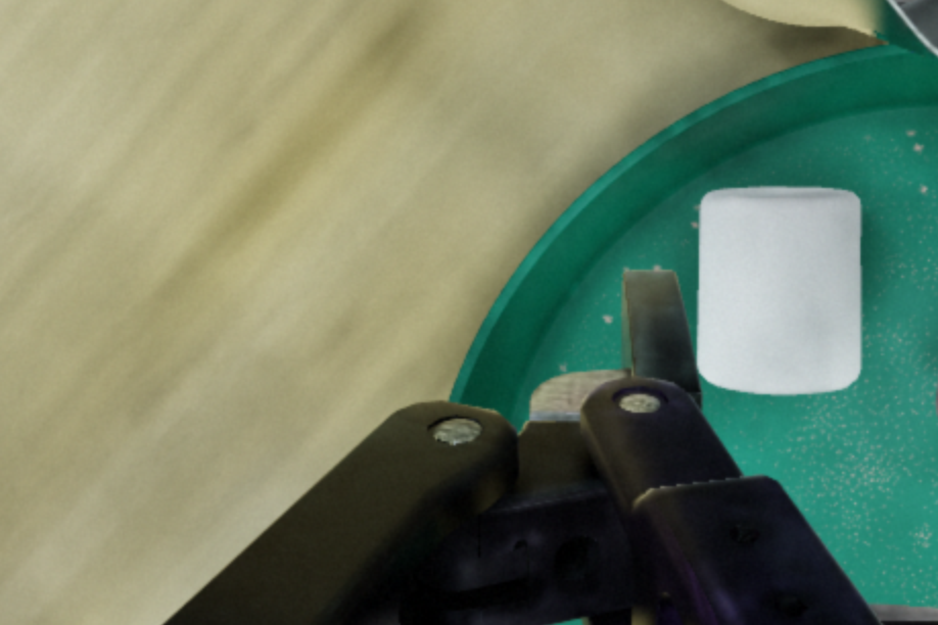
[request] Along the viewing direction, how far away is the marshmallow located at (800, 311)? Tell me briefly.
[reply] Around 19.5 centimetres.
[request] What width must the gripper clear to close on the marshmallow located at (800, 311)? Tell me briefly.
[reply] Best guess: 2.6 centimetres.
